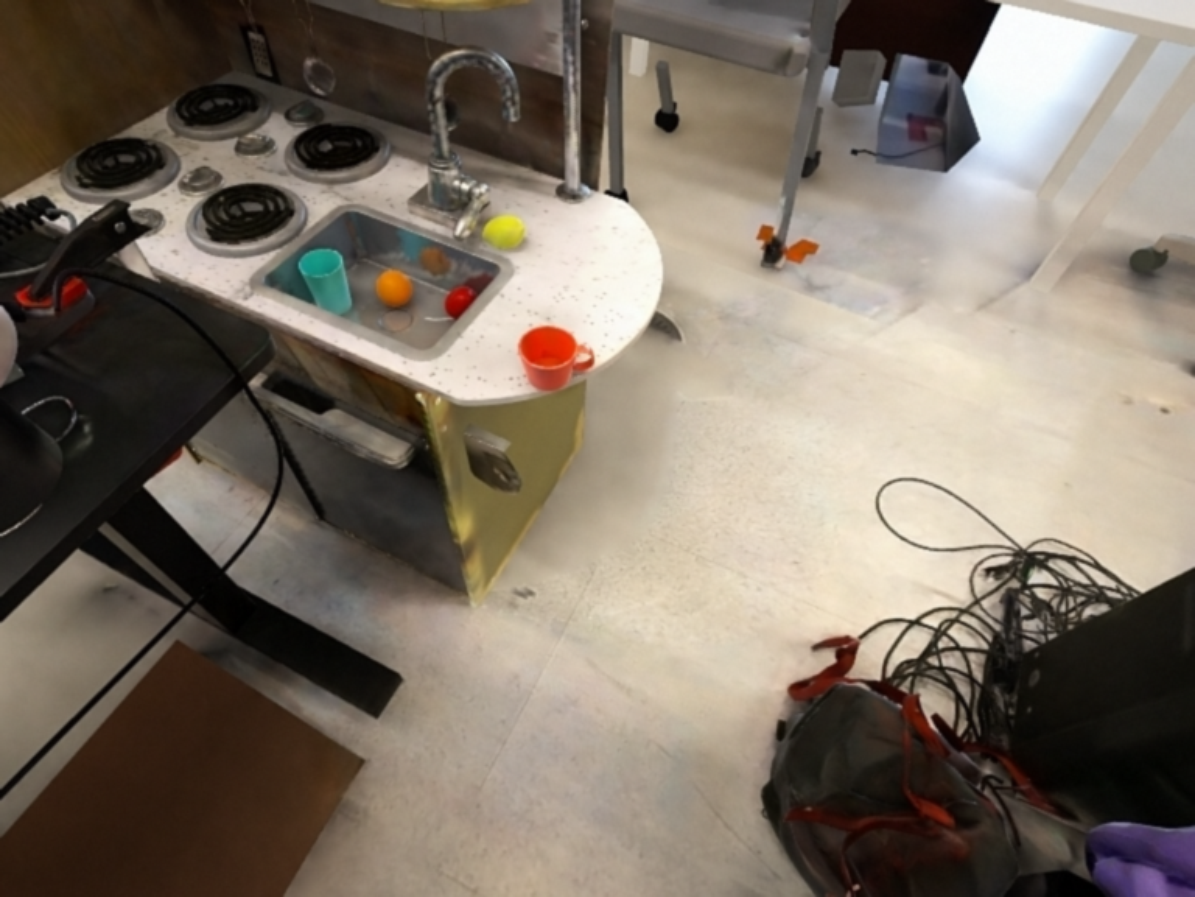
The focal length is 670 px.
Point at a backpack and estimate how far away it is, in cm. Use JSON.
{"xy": [848, 812], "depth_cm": 71.0}
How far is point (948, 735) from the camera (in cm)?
70.7
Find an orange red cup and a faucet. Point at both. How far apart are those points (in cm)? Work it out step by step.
Orange red cup: at (553, 344), depth ≈ 68.8 cm
Faucet: at (500, 66), depth ≈ 70.0 cm
Difference across the image ≈ 29.7 cm
Depth difference = 70.0 - 68.8 = 1.2 cm
Distance = sqrt(difference across the image^2 + depth difference^2) = sqrt(29.7^2 + 1.2^2) = 29.7 cm
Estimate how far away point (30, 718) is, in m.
0.991
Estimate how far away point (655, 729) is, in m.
1.027
